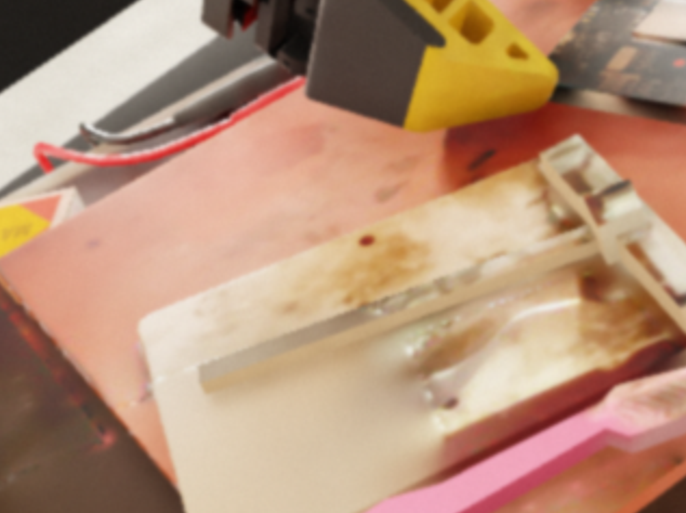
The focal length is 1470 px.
Estimate, in the real 3D scene, the distance from the black probe @ [204, 107] to the white board holder @ [535, 245]. Tell me briefly. -> It's about 175 millimetres.
Note to self: check how much farther the black probe @ [204, 107] is from the camera than the white board holder @ [535, 245]. Tell me briefly. -> Approximately 143 millimetres.
how far between point [198, 498] and point [451, 29]
Tell me briefly. -> They're about 135 millimetres apart.
does point [576, 364] sit further than 100 millimetres away from the lens -> Yes
